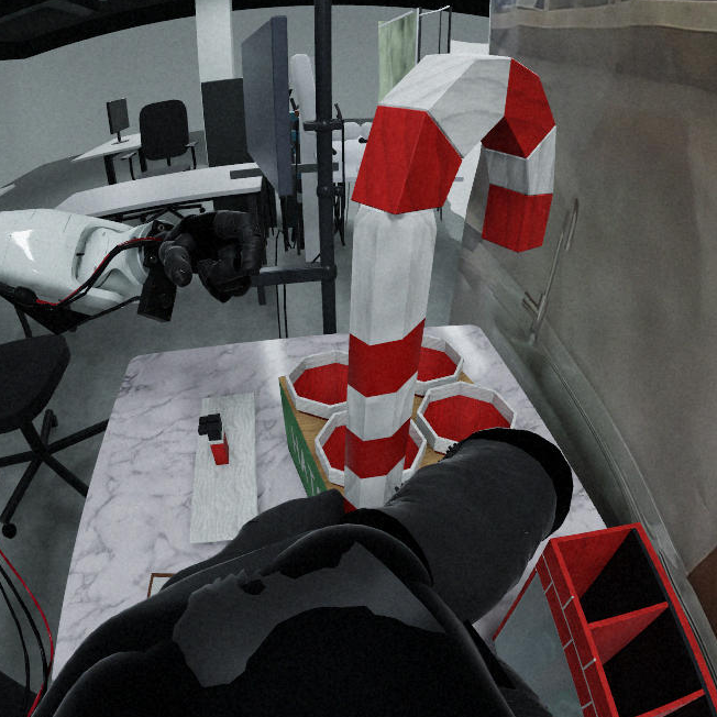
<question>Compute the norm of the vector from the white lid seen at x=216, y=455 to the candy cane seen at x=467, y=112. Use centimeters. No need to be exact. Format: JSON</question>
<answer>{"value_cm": 60}</answer>
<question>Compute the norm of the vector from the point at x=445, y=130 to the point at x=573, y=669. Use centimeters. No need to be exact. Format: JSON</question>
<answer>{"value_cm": 30}</answer>
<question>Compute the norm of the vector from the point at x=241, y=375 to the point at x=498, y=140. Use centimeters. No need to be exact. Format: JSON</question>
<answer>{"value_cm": 76}</answer>
